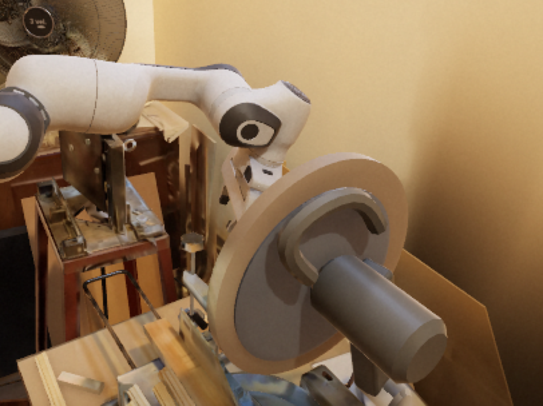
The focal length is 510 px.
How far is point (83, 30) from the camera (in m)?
1.876
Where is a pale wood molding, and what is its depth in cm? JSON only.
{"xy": [47, 378], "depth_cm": 99.4}
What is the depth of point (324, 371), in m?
0.905
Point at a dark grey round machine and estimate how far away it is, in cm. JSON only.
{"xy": [285, 278], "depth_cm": 64.0}
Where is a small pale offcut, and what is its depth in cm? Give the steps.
Location: (86, 385)
Endpoints: (58, 377), (102, 389)
Size in the image = √((102 - 58)² + (389 - 377)²) = 46 px
True size ≈ 9.2 cm
Distance from the camera = focal length · true size / size in the image = 510 · 9.2 / 46 = 102.0 cm
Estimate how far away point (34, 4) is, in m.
1.840
